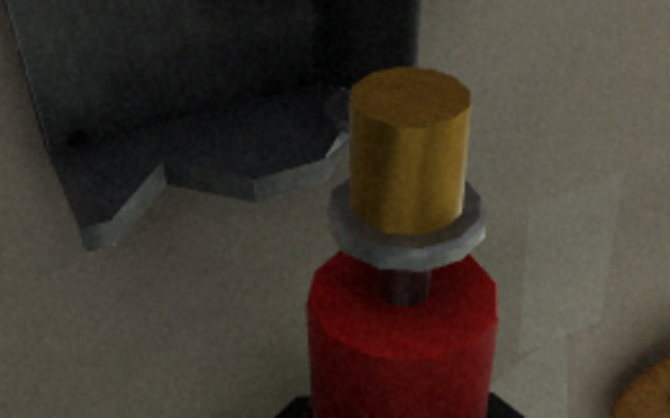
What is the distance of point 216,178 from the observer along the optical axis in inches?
8.29

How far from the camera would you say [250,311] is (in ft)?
0.946

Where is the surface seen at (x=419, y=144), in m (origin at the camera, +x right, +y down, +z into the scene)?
(0.009, -0.007, 0.097)

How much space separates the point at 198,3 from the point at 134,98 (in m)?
0.029

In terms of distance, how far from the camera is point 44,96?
21.2 cm

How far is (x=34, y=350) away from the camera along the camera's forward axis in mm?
259

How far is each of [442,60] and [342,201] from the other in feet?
0.545

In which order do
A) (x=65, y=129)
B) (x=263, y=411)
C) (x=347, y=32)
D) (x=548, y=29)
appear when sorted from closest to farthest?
(x=347, y=32)
(x=65, y=129)
(x=548, y=29)
(x=263, y=411)

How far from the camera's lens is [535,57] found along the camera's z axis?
284 mm

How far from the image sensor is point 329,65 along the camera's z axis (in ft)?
0.675

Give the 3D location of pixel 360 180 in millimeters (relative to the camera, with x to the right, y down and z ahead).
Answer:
(3, -3, 104)

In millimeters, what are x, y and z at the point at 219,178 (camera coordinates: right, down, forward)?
(-27, -7, 210)

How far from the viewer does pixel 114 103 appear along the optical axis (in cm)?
22.1

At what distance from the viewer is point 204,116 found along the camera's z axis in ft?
0.756

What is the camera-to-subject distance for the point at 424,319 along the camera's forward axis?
114mm

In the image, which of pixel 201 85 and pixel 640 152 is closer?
pixel 201 85

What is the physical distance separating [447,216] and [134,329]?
7.32 inches

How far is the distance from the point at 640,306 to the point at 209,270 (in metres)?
0.217

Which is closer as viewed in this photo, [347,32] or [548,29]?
[347,32]

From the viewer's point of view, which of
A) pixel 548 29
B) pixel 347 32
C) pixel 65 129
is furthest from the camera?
pixel 548 29

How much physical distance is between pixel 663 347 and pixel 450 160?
362mm

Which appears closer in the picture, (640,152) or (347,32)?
(347,32)

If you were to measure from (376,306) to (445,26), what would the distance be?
16.2 centimetres
